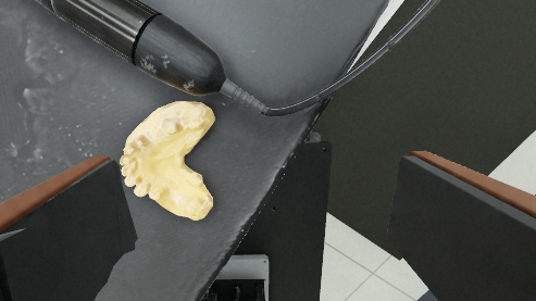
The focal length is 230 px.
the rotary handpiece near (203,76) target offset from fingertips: left 2.4 centimetres, then up 3.1 centimetres, then forward 5.6 centimetres
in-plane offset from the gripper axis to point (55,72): left 11.6 centimetres, then up 3.3 centimetres
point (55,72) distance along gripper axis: 8.4 centimetres
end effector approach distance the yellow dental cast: 6.8 centimetres
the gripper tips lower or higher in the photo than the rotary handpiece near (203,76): lower
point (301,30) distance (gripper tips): 10.6 centimetres
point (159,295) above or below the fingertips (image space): below
